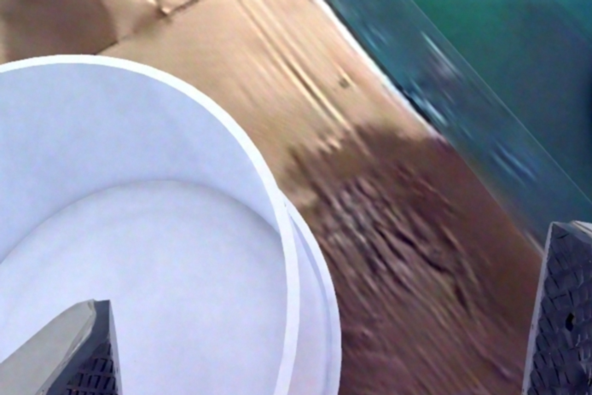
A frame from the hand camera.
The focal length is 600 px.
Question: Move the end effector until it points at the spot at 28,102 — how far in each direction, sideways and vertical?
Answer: Left by 9.7 centimetres, then up by 1.7 centimetres.

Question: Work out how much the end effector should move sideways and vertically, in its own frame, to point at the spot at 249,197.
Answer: Left by 2.8 centimetres, then down by 2.1 centimetres.

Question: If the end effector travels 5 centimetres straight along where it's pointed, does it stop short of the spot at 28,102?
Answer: Yes.

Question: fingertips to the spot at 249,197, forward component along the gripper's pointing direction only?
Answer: ~11.4 centimetres.

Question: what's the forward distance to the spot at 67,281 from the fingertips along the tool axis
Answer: ~12.2 centimetres.

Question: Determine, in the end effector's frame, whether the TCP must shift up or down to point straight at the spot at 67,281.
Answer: Down.

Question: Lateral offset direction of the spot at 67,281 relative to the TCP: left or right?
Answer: Left.

